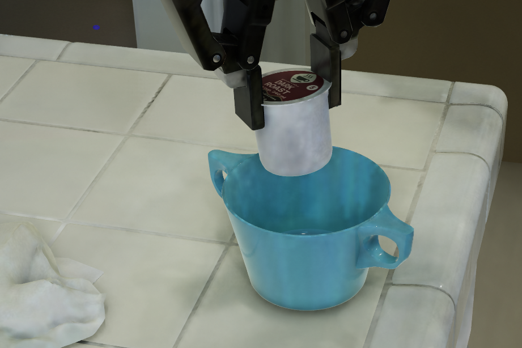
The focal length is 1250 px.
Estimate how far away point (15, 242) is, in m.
0.756
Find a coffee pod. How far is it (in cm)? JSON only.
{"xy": [292, 150], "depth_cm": 67.4}
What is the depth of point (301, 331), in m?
0.718
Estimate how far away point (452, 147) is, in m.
0.872
